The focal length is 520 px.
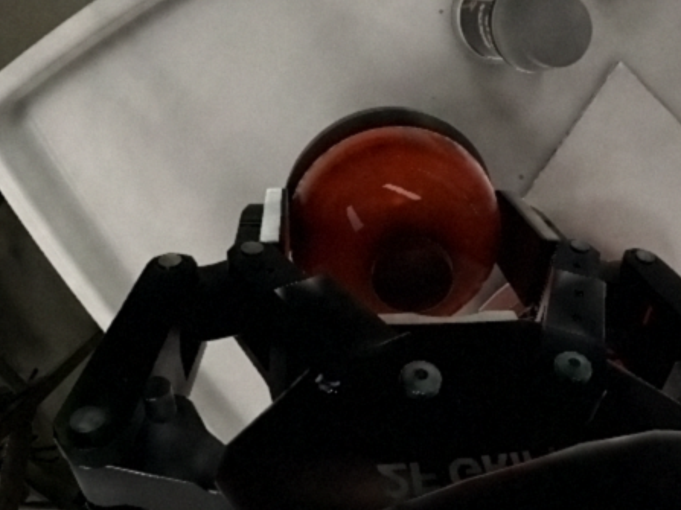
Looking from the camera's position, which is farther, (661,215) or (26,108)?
(661,215)

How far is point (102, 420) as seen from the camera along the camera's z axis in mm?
69

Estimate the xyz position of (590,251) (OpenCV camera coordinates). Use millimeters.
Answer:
(65, 0, 124)

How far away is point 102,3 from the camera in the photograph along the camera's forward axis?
179 mm

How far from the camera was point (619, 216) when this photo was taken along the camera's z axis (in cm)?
27.0

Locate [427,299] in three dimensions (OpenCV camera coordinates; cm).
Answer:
(2.3, 1.2, 13.7)

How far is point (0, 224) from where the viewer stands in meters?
1.019

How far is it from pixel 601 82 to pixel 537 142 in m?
0.048

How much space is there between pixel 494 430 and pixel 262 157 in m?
0.194

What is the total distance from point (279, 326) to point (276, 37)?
0.164m

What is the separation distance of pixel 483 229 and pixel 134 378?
0.325 feet

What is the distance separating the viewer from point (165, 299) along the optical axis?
0.329ft

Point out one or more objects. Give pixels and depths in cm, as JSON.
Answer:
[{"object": "grey shaker", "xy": [547, 23], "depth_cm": 15.4}]

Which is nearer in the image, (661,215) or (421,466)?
(421,466)

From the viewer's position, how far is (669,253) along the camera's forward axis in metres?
0.285

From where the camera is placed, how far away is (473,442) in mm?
74

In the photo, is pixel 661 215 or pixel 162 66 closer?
pixel 162 66

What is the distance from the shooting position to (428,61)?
22.7cm
